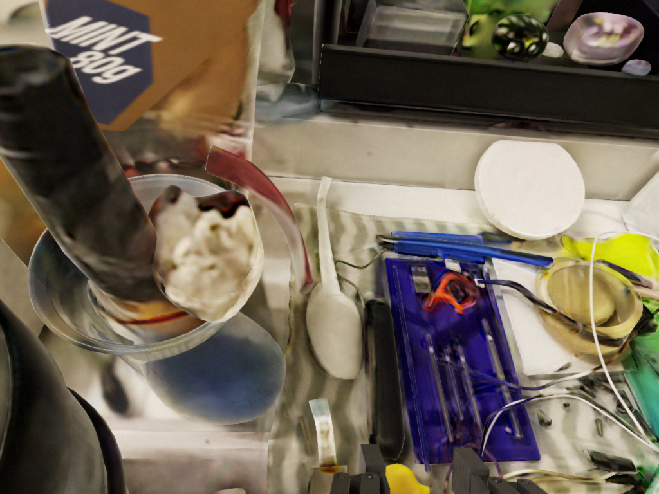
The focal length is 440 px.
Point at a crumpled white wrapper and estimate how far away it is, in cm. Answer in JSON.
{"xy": [202, 271], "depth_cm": 16.4}
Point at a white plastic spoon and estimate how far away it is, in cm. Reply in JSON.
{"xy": [327, 305], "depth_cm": 27.7}
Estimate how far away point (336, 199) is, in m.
0.350
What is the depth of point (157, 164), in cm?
23.8
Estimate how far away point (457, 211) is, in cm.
35.6
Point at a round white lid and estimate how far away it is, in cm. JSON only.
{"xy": [521, 196], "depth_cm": 32.0}
